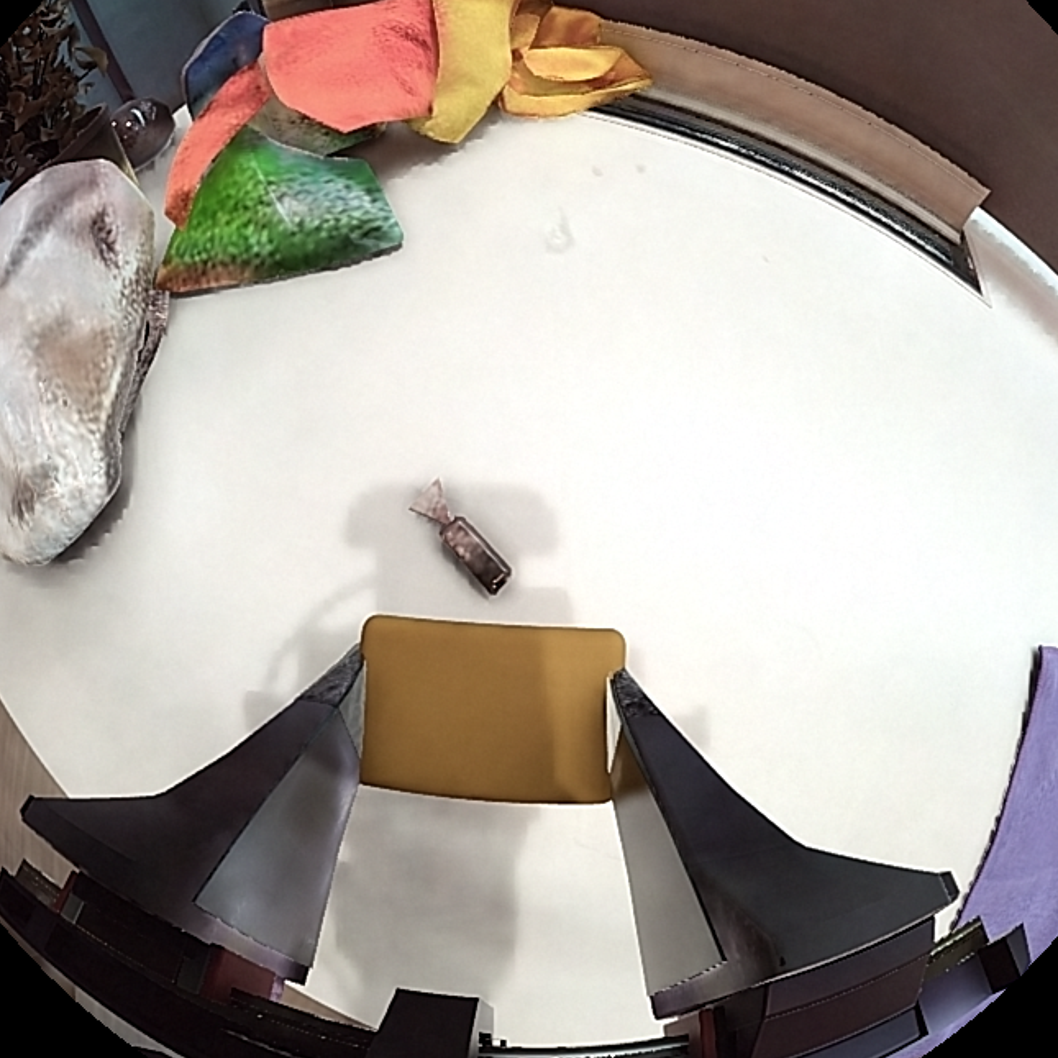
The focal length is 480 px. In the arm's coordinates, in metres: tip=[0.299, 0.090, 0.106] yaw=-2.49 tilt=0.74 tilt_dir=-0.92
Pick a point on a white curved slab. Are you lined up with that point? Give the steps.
White curved slab: at (64, 237)
Going straight down, the gripper lands at: (506, 659)
Gap right in the image ≈ -0.225 m
Gap up in the image ≈ 0.160 m
Image right, in the arm's axes = (cos(yaw), sin(yaw)) = (cos(-2.49), sin(-2.49)) = (-0.795, -0.606)
Image up, in the arm's axes = (-sin(yaw), cos(yaw)) = (0.606, -0.795)
Move = gap right × image right + gap up × image up = -0.225 × (-0.795, -0.606) + 0.160 × (0.606, -0.795) = (0.276, 0.009) m
New position = tip + move = (0.299, 0.090) + (0.276, 0.009) = (0.575, 0.099) m
Distance to move = √(0.276² + 0.009²) = 0.276 m
Lined up (within 0.02 m)? 0.276 ≥ 0.02, so no
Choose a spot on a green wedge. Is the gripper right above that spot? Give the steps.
Green wedge: at (248, 197)
Going straight down, the gripper lands at: (506, 659)
Gap right in the image ≈ -0.166 m
Gap up in the image ≈ 0.235 m
Image right, in the arm's axes = (cos(yaw), sin(yaw)) = (cos(-2.49), sin(-2.49)) = (-0.795, -0.606)
Image up, in the arm's axes = (-sin(yaw), cos(yaw)) = (0.606, -0.795)
Move = gap right × image right + gap up × image up = -0.166 × (-0.795, -0.606) + 0.235 × (0.606, -0.795) = (0.274, -0.086) m
New position = tip + move = (0.299, 0.090) + (0.274, -0.086) = (0.573, 0.004) m
Distance to move = √(0.274² + (-0.086)²) = 0.287 m
Lined up (within 0.02 m)? 0.287 ≥ 0.02, so no
